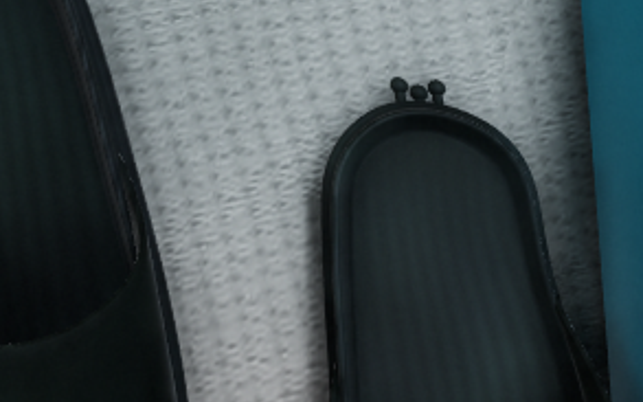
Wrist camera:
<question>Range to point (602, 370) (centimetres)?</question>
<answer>30.0 centimetres</answer>
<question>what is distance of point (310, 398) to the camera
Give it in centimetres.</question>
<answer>29.2 centimetres</answer>
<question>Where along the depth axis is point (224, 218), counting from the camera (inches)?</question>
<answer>11.3 inches</answer>
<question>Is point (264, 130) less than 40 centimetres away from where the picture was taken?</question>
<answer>Yes</answer>
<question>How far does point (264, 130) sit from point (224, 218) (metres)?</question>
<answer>0.040 metres</answer>
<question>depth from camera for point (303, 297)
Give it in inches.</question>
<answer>11.4 inches</answer>
